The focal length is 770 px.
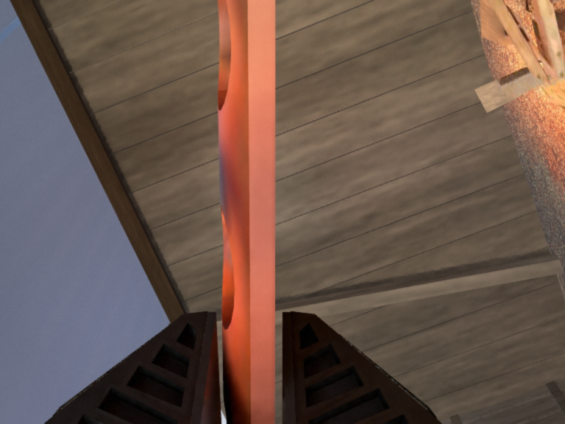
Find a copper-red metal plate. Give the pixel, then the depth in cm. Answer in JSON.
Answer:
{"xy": [251, 92], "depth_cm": 7.9}

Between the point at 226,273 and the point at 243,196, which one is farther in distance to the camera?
the point at 226,273

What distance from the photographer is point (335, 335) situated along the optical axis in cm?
9.8

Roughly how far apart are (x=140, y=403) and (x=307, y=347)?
2.1 centimetres

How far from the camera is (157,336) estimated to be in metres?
0.098

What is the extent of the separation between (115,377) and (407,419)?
34 millimetres

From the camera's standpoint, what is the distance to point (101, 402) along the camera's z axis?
0.288 feet

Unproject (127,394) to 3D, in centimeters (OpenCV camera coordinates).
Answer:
(-1.8, 2.1, 8.9)

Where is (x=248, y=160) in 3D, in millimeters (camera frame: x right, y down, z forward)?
(-4, -5, 81)

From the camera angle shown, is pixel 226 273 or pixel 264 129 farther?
pixel 226 273

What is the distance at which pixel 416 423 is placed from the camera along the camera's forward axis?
8.5 cm

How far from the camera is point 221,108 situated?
0.092 metres

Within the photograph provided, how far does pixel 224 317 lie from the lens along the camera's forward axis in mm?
101

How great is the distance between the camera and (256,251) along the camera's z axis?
0.084m

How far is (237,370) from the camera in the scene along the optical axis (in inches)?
3.62
